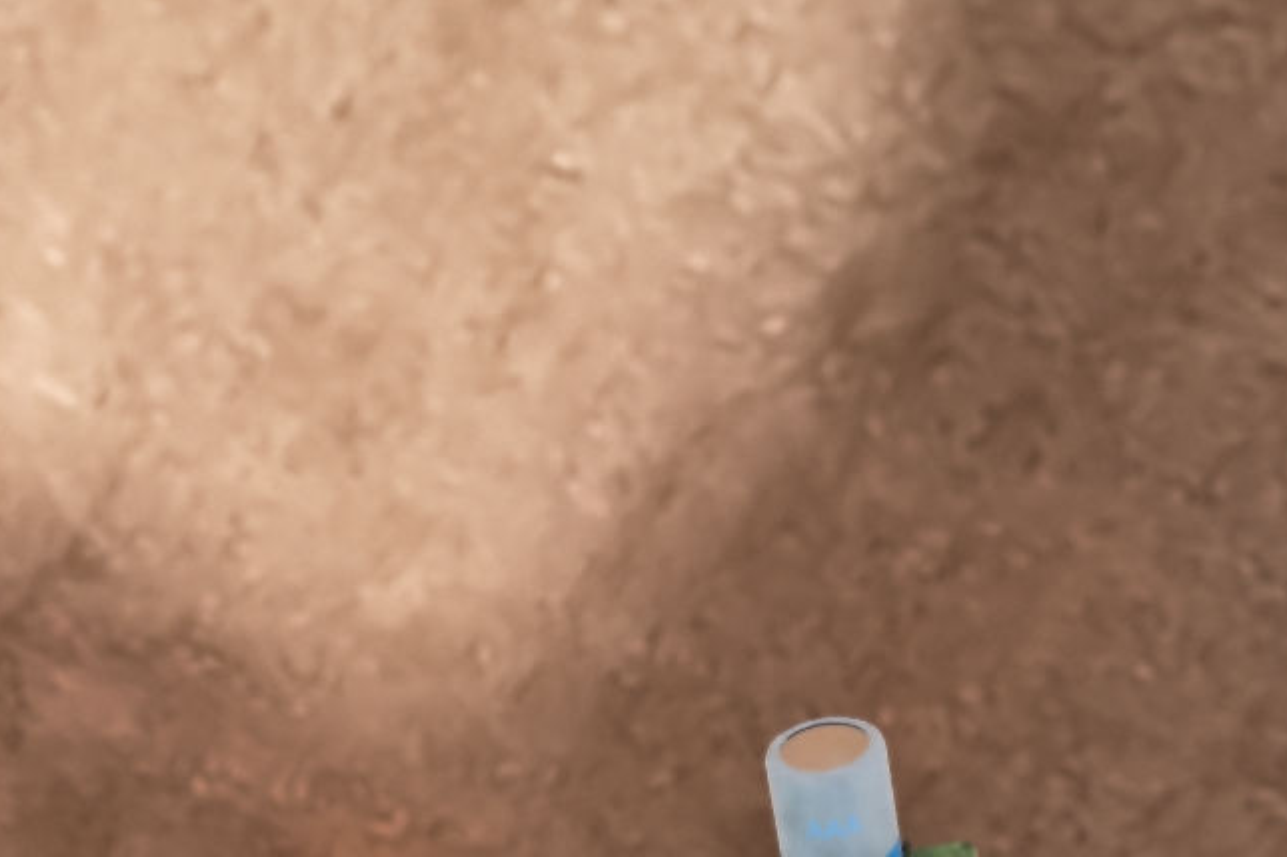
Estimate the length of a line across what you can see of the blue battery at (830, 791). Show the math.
Actual size ≈ 1.0 cm
Opposite edges: (771, 800), (890, 782)
Size in pixels = √((890 − 771)² + (800 − 782)²) = 120 px
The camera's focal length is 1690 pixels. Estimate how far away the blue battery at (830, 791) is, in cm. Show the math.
Depth = focal length × actual size ÷ size in pixels = 1690 × 1.0 ÷ 120 = 14.1 cm
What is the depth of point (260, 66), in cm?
18.2
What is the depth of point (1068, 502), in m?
0.199
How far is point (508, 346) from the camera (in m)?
0.191
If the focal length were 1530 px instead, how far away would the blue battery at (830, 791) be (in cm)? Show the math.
Depth = focal length × actual size ÷ size in pixels = 1530 × 1.0 ÷ 120 = 12.8 cm
